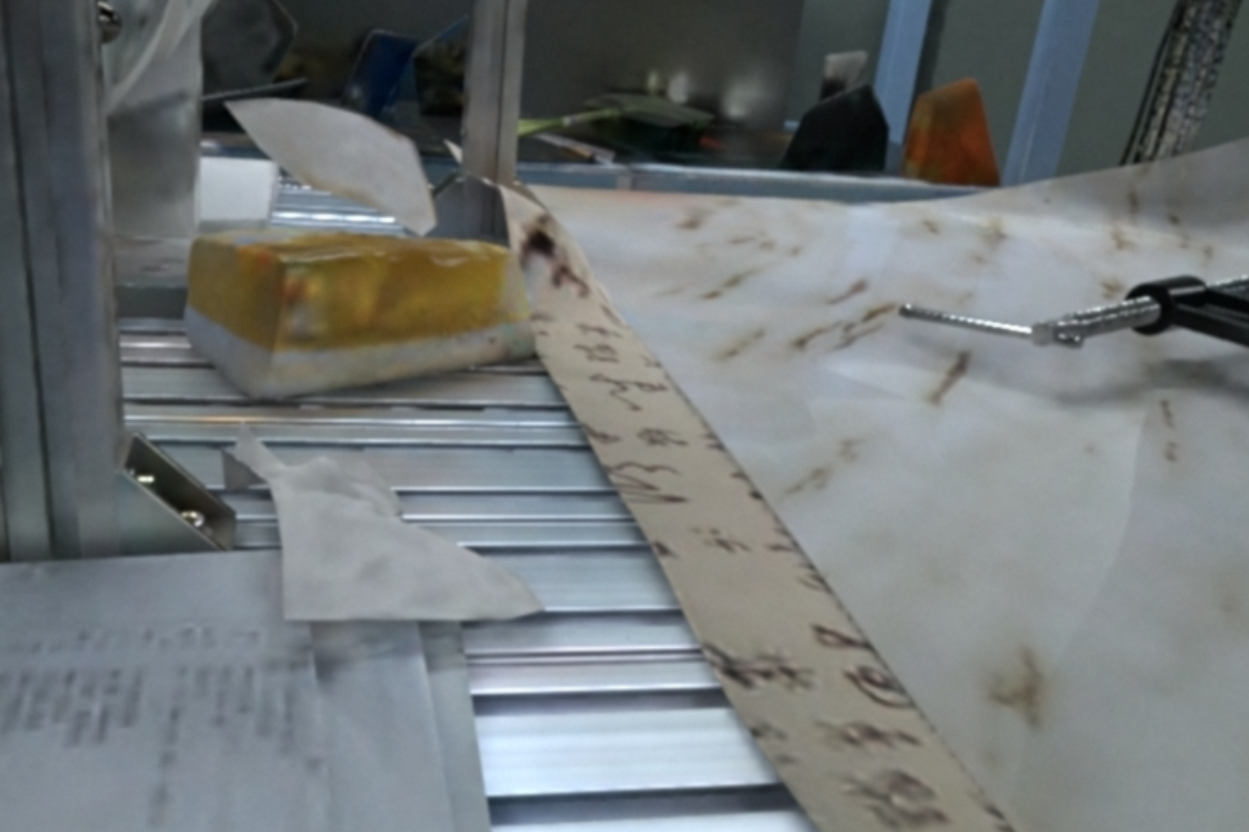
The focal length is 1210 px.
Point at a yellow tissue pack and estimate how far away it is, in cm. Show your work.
Location: (386, 303)
Endpoints: (185, 318), (527, 301)
Apparent size = √((527 - 185)² + (318 - 301)²) = 342 px
Actual size ≈ 14.8 cm
Depth = focal length · actual size / apparent size = 1210 · 14.8 / 342 = 52.4 cm
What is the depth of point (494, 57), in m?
0.709
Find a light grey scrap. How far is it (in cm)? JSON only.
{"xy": [340, 579], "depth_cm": 32.8}
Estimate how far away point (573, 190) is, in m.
0.882
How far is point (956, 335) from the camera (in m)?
0.638
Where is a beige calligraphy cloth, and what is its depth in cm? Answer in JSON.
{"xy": [933, 826], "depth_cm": 27.5}
